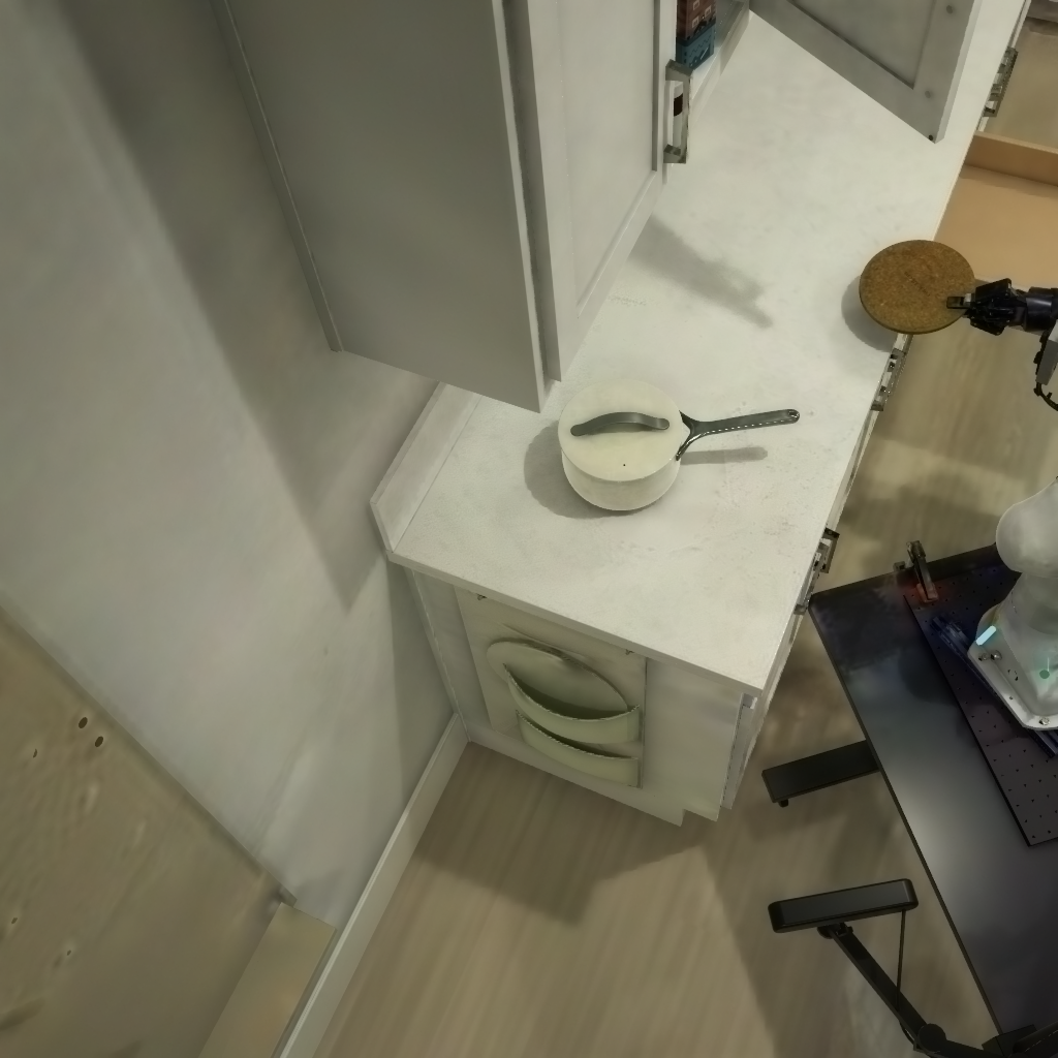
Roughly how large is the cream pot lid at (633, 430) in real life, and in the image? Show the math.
Actual size ≈ 20.1 cm
Edge pixels: (557, 430), (682, 430)
Size in the image = 682 − 557 = 125 px
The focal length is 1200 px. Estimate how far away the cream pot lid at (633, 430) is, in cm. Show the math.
Depth = focal length × actual size ÷ size in the image = 1200 × 20.1 ÷ 125 = 193.0 cm
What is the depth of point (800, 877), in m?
2.592
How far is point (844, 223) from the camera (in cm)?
227.2
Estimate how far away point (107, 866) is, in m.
1.445
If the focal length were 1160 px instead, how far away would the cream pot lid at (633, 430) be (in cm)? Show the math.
Depth = focal length × actual size ÷ size in the image = 1160 × 20.1 ÷ 125 = 186.5 cm
